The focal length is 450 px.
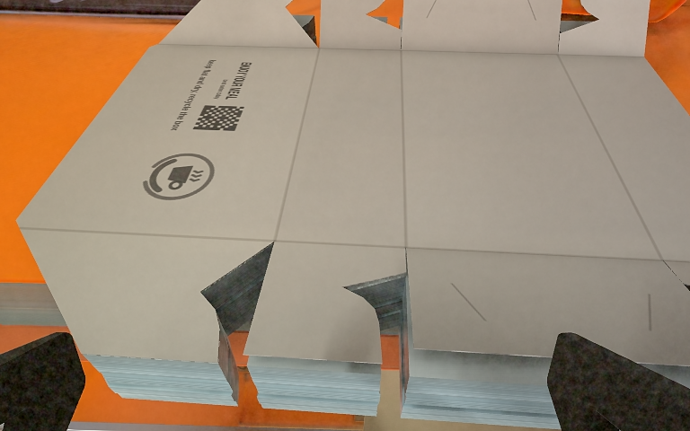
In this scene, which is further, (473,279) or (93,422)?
(93,422)

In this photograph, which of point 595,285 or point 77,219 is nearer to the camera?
point 595,285

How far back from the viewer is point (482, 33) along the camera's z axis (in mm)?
299

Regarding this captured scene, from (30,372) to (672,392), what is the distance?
0.340 feet

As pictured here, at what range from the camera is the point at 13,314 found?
0.217m

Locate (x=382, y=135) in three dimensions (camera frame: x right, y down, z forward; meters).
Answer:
(0.020, -0.043, 0.240)

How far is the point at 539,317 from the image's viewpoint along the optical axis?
0.502 feet

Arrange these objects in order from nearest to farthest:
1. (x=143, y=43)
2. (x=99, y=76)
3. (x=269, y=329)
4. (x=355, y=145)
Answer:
(x=269, y=329) → (x=355, y=145) → (x=99, y=76) → (x=143, y=43)

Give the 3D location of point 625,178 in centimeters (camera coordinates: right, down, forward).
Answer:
(13.6, -1.8, 21.5)

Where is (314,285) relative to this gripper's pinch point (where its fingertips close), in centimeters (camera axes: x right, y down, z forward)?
(-0.6, -0.3, 7.8)

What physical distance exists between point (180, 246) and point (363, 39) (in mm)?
194

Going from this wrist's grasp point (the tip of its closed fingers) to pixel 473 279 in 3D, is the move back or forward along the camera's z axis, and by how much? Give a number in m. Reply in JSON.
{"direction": "forward", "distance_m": 0.076}

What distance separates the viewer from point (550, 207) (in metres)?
0.202

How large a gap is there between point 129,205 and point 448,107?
0.581ft

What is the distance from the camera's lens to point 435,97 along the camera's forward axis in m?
0.264

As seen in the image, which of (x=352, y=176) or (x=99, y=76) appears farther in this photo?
(x=99, y=76)

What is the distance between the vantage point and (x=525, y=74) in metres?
0.281

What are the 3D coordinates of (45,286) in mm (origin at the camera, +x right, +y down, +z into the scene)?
(-149, 36, 222)

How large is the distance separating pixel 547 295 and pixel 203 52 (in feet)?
0.861

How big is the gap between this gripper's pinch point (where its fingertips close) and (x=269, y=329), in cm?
6.7

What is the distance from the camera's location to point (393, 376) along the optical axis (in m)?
0.611

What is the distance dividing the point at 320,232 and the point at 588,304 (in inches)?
4.20

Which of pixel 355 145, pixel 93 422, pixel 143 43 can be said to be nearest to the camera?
pixel 355 145

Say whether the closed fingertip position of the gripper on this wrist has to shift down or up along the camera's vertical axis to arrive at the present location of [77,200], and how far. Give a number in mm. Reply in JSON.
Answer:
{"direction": "up", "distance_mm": 37}

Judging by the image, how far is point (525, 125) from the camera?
9.64 inches

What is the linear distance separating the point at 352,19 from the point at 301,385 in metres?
0.242

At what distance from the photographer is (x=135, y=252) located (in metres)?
0.187
